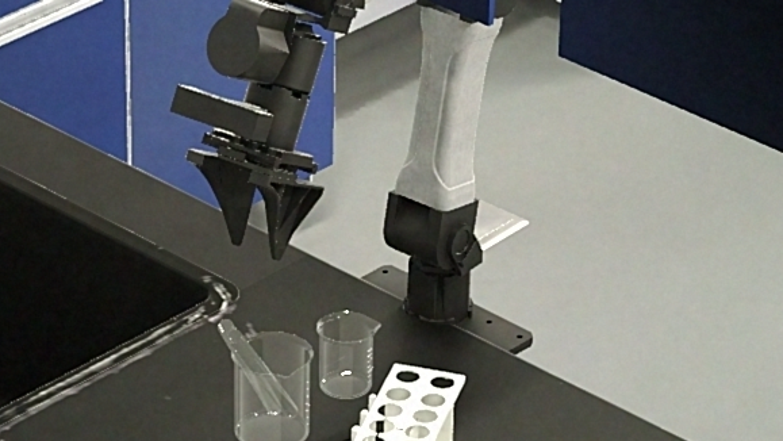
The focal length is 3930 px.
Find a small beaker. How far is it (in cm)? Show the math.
Position in the image: (342, 369)
Edge pixels: (348, 311), (348, 399)
Apparent size = 399 - 311 = 88 px
True size ≈ 8.5 cm
Distance from the camera = focal length · true size / apparent size = 3930 · 8.5 / 88 = 379.6 cm
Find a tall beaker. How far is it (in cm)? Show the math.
Position in the image: (279, 414)
Edge pixels: (233, 391), (309, 391)
Apparent size = 309 - 233 = 76 px
True size ≈ 7.1 cm
Distance from the camera = focal length · true size / apparent size = 3930 · 7.1 / 76 = 367.1 cm
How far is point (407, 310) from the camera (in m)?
3.908
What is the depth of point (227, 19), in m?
3.485
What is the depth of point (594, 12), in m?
2.536
